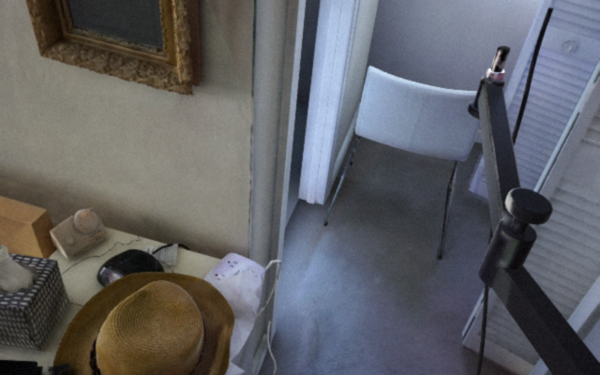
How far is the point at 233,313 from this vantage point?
98.6 cm

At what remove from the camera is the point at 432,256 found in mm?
2137

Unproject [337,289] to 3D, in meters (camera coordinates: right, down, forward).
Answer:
(0.149, 0.400, 1.956)

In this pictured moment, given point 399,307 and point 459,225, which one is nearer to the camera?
point 399,307

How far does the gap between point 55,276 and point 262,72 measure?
1.790ft

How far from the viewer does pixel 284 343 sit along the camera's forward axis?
1.75 m

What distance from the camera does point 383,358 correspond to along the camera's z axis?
1737mm

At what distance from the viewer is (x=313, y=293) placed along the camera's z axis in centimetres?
192.8

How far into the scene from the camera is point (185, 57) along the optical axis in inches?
32.89

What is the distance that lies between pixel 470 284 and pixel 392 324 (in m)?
0.41

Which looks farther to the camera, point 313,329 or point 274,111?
point 313,329

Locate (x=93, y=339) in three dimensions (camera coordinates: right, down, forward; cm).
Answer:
(-36.3, 26.8, 87.4)

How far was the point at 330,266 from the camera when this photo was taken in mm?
2042

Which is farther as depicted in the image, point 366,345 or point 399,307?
point 399,307

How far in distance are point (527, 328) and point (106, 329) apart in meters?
0.66

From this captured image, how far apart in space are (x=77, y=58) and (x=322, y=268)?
4.444 ft

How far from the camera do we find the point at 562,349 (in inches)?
11.64
